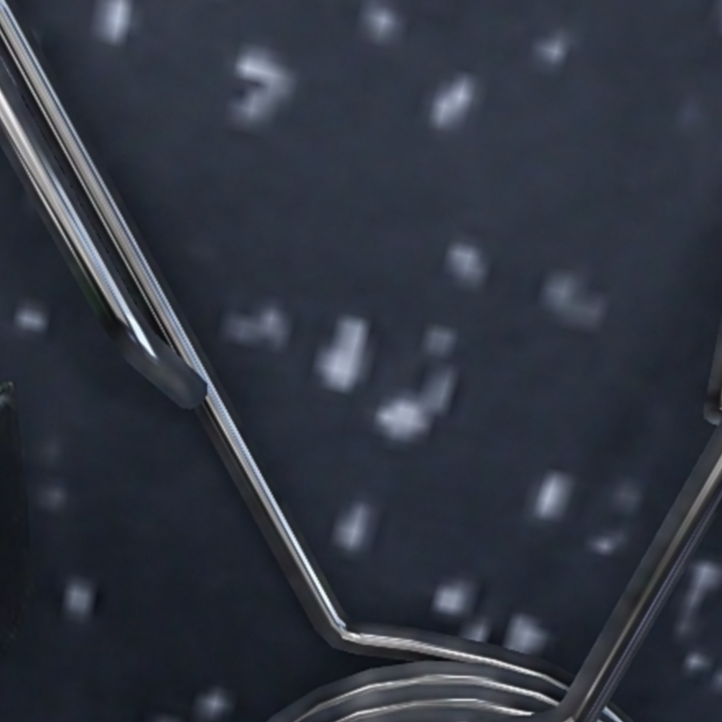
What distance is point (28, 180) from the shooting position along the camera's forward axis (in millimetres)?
102

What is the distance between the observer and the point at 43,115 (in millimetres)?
113

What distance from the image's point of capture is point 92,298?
0.105m

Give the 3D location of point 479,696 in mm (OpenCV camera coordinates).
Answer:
(13, 36, 123)

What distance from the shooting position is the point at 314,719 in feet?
0.410

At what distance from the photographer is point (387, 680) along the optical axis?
0.418 ft

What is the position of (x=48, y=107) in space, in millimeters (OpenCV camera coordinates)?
(-30, -25, 113)

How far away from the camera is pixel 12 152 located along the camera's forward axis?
3.98 inches

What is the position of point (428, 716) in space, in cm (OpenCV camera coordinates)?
(0.7, 3.7, 11.9)

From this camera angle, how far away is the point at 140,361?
0.108 metres

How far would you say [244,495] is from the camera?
0.412 ft

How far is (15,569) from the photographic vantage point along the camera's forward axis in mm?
112
